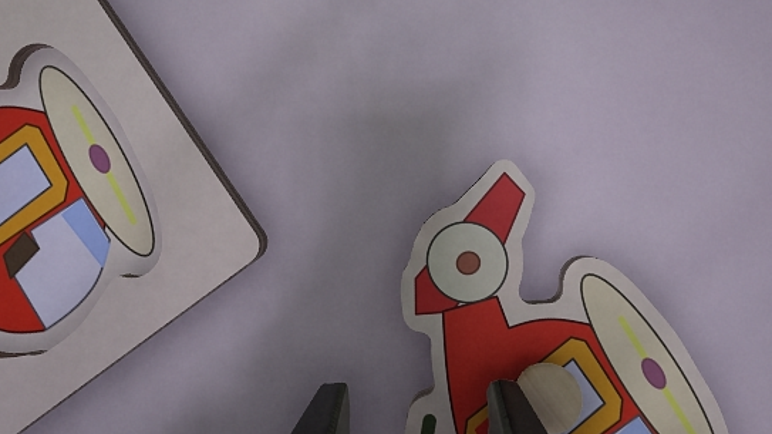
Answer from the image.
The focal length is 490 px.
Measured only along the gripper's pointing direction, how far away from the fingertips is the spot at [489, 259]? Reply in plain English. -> 0.018 m from the fingertips.
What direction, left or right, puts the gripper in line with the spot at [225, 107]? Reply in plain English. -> Confirmed: left.
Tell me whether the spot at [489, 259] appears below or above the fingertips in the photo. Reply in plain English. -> The spot at [489, 259] appears above the fingertips in the photo.
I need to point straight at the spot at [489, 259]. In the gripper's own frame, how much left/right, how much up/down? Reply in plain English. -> You'd move 0.015 m right and 0.020 m up.
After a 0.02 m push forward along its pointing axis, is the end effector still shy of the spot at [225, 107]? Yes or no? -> Yes
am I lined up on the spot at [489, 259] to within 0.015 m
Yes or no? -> No
